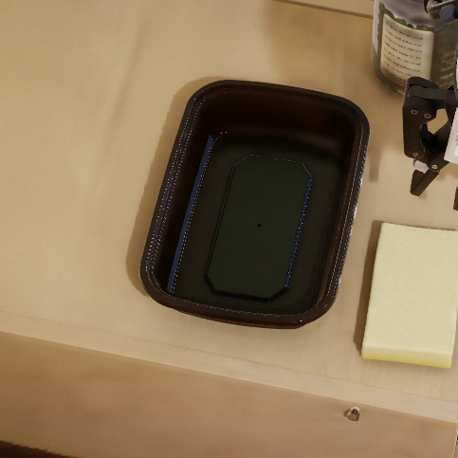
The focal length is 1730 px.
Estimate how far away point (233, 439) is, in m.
1.348
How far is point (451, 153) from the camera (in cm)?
107.4
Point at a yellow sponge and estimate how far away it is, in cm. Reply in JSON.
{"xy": [425, 256], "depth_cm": 131.7}
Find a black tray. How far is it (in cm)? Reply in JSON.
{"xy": [259, 175], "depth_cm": 137.5}
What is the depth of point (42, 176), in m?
1.366
